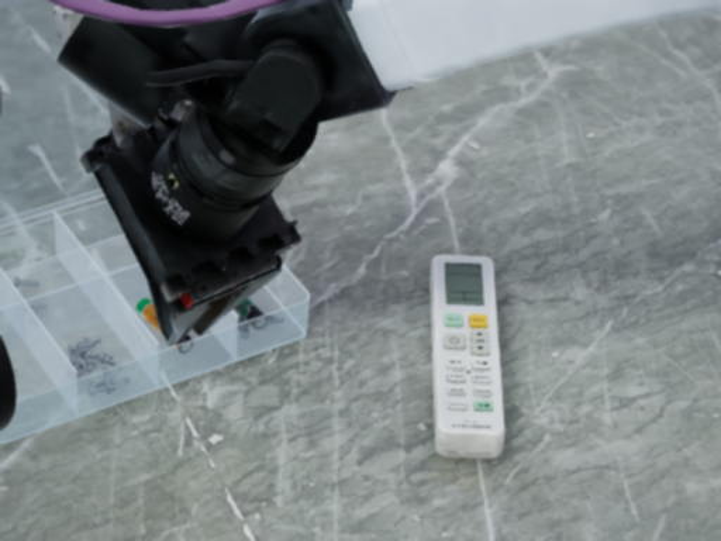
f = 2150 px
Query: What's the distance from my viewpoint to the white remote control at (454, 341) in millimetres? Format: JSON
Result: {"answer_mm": 1181}
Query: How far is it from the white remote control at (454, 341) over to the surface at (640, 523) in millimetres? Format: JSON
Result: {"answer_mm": 149}
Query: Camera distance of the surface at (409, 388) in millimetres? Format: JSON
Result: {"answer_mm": 1182}
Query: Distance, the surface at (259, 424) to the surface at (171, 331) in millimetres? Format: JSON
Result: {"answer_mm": 73}
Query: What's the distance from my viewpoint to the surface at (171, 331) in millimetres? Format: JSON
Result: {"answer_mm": 1173}
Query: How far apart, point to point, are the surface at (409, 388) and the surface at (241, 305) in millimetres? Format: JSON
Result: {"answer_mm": 107}
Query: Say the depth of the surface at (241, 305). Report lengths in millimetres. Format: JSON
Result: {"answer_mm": 1208}
